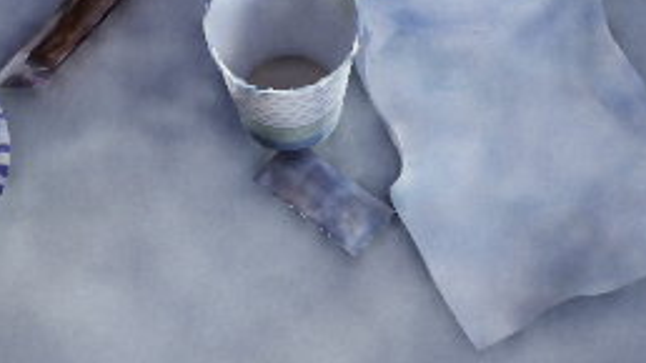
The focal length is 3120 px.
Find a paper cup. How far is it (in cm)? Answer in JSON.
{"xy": [266, 48], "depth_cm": 181.7}
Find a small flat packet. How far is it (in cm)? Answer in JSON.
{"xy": [311, 184], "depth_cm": 179.1}
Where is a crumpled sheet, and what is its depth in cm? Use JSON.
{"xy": [461, 48], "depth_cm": 181.7}
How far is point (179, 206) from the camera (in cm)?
180.0
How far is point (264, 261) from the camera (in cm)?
178.1
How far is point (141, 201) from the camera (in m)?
1.803
